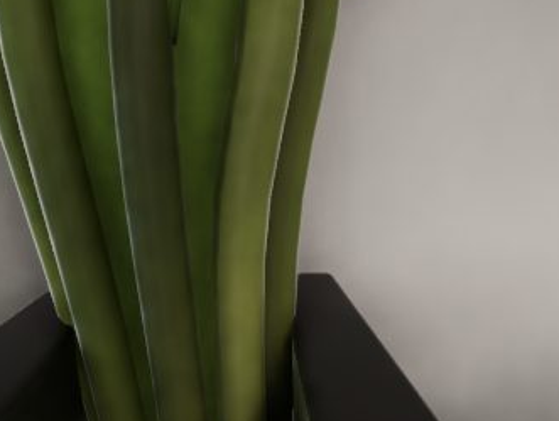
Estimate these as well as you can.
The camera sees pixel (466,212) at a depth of 10.3 cm.
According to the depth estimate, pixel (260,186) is 6.7 cm from the camera.
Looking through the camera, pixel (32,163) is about 6.8 cm away.
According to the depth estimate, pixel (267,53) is 6.5 cm from the camera.
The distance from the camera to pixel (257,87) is 6.5 cm.
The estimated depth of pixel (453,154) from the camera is 10.4 cm.
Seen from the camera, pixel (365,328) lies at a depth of 7.2 cm.
